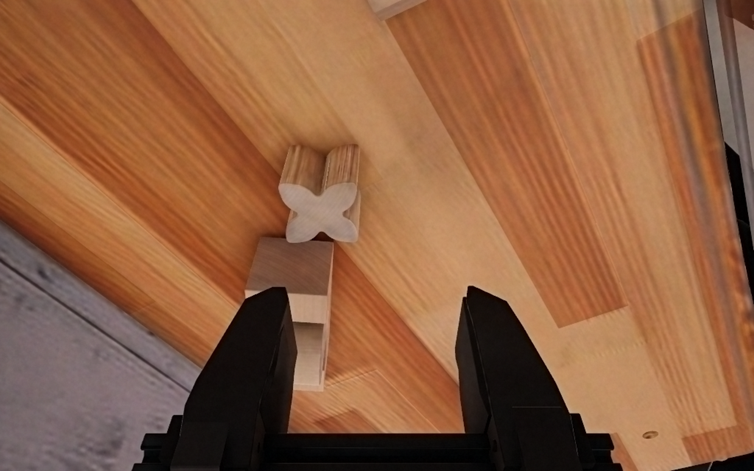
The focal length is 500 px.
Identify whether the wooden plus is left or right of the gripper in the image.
left
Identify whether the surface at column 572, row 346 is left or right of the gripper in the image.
right
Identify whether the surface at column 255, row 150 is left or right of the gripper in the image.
left
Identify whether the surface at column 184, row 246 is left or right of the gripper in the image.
left
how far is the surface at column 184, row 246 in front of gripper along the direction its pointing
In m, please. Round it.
around 0.06 m
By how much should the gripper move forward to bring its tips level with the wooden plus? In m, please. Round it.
around 0.04 m
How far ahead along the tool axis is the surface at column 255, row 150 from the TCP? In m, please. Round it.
around 0.06 m
